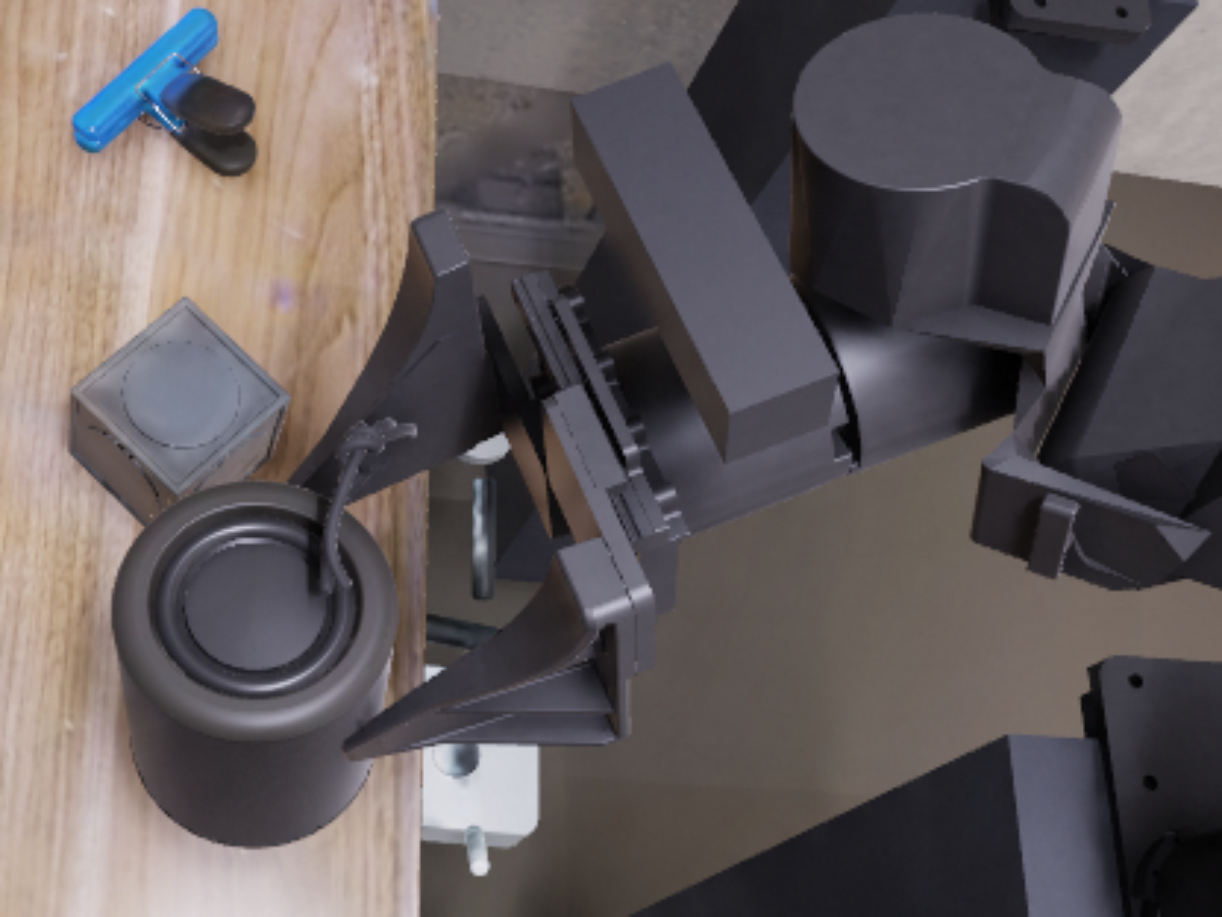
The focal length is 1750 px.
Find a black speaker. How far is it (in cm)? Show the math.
Position in the image: (239, 727)
Edges: (112, 614), (395, 640)
Size in pixels = √((395 - 112)² + (640 - 614)²) = 284 px
True size ≈ 7.8 cm
Distance = focal length × true size / size in pixels = 1750 × 7.8 / 284 = 48.1 cm
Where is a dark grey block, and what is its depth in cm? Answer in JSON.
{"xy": [133, 427], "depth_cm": 59.7}
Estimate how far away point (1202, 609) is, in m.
1.720
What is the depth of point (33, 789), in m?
0.601
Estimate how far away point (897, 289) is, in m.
0.417
